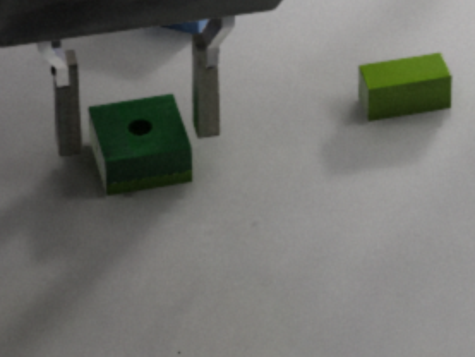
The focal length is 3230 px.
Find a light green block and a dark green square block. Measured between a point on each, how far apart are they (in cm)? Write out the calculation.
Light green block: pixel (427, 86), depth ≈ 222.6 cm
Dark green square block: pixel (124, 150), depth ≈ 216.7 cm
Difference in the image plane ≈ 21.1 cm
Depth difference = 222.6 − 216.7 = 5.9 cm
Total distance = √(difference in the image plane² + depth difference²) = √(21.1² + 5.9²) = 21.9 cm
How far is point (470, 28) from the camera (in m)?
2.314
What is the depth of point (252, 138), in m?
2.223
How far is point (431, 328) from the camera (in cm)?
207.4
